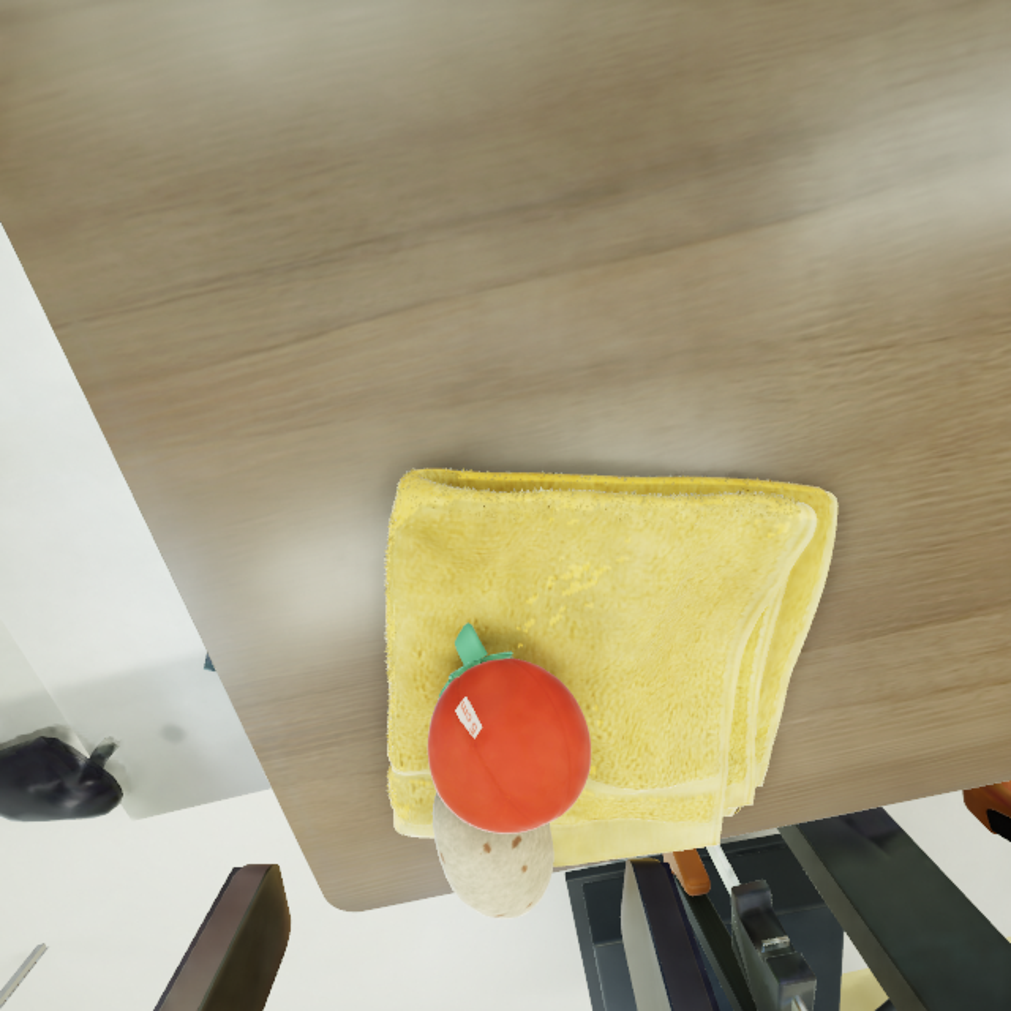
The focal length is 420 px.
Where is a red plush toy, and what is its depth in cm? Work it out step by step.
Location: (492, 743)
Edges: (436, 704), (581, 792)
Span in pixels = √((581 − 436)² + (792 − 704)²) = 170 px
Physical span ≈ 5.1 cm
Distance from the camera = focal length × physical span / span in pixels = 420 × 5.1 / 170 = 12.6 cm
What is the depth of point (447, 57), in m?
0.13
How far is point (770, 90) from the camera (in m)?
0.14
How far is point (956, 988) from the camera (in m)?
0.26
